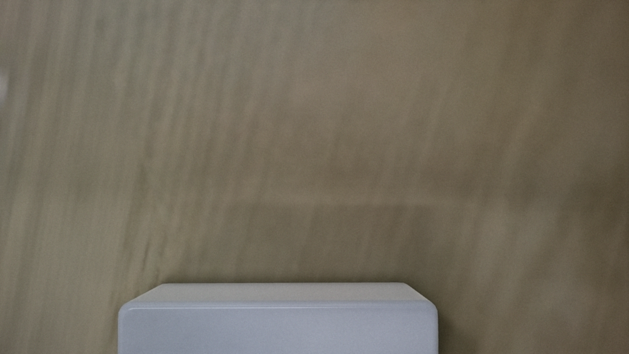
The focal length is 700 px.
Operator: Tell me how far into the scene the spot at (507,92) sits, measured from the camera. Use cm.
Robot: 15.3 centimeters
Operator: So how far away from us is the spot at (417,190) in this picture? Use cm.
Robot: 15.2 centimeters
Operator: Checking: how far is the spot at (415,62) from my camera right now? Use cm.
Robot: 15.3 centimeters
